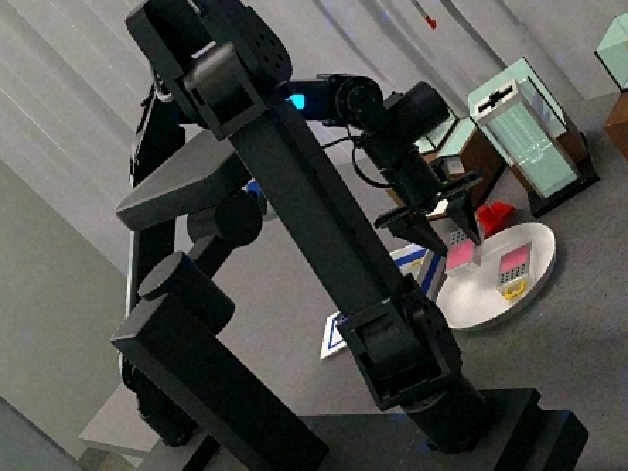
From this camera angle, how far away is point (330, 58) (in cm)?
191.4

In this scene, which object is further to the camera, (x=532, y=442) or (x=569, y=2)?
(x=569, y=2)

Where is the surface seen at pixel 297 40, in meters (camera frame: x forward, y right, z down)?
(1.957, -0.032, -0.383)

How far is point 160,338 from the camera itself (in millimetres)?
968

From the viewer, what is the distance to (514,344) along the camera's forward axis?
1195mm

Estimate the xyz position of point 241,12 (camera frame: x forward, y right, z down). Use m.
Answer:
(0.810, -0.059, -0.181)

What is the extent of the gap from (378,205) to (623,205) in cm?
61.5

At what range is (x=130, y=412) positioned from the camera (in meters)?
1.878

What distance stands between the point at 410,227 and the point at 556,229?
19.8 cm

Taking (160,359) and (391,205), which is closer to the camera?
(160,359)

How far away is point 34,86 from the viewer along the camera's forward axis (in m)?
2.785

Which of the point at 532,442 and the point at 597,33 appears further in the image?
the point at 597,33

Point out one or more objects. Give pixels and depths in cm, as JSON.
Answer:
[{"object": "cartridge", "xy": [461, 249], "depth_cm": 131.2}, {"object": "tall case", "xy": [526, 140], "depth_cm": 132.4}]

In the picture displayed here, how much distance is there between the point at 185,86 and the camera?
830 millimetres

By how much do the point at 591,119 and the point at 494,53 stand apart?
0.252 metres

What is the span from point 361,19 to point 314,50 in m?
0.189

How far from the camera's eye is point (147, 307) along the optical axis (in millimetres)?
990

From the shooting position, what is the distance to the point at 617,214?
4.100ft
